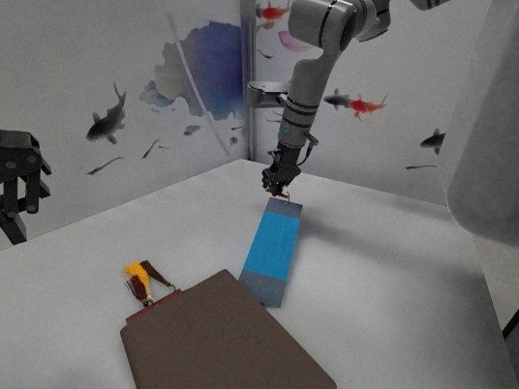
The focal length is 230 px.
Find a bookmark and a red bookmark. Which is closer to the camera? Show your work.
Bookmark: pixel (281, 223), depth ≈ 43.3 cm
Red bookmark: pixel (137, 283), depth ≈ 35.2 cm
Comparison: 35.2 < 43.3
Closer to the camera: red bookmark
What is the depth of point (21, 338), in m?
0.279
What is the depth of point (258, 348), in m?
0.255
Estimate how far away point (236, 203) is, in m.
0.599
